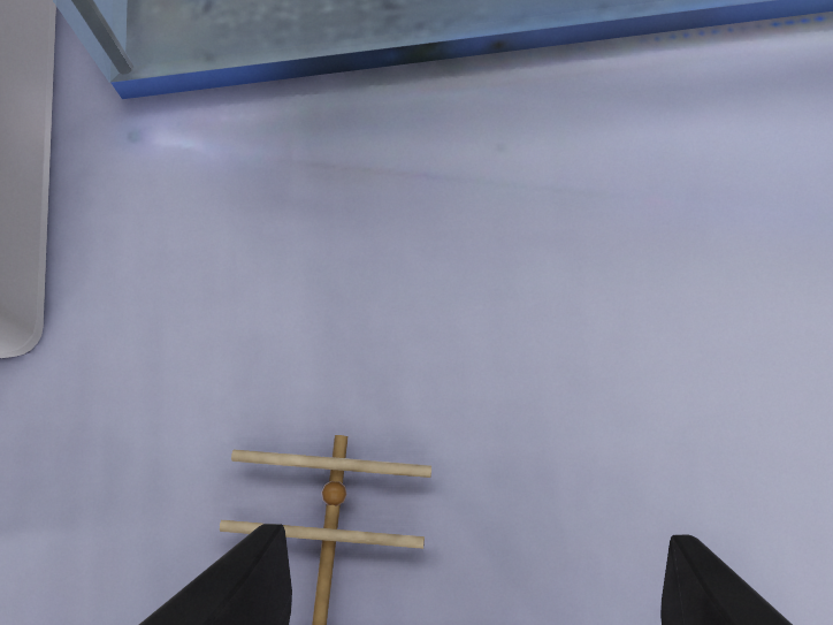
Q1. Verify: TCP axis passes within 0.7 inches of the thin wooden stick @ (413,540). Answer in JSON.
A1. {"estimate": false}

Q2. Determine how far the end effector tips are from the spot at (626,31). (Unit: inches) Answer in JSON.
A2. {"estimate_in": 6}

Q3. how far till the fingertips are even with the spot at (328,505)
(Unit: inches) Answer in JSON.
A3. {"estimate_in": 2}

Q4. Need the left-right offset of the spot at (120,82) wrt the fingertips. (Unit: inches) Answer in JSON. Use signs: + is left.
A4. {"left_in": 3}

Q5. If the jaws kept going straight ahead, would they pass within 0.7 inches of the spot at (328,505)? Answer in JSON.
A5. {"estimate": false}

Q6. Along the approach axis, how far is the spot at (120,82) ahead of the jaws? (Unit: inches) Answer in JSON.
A6. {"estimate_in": 4}

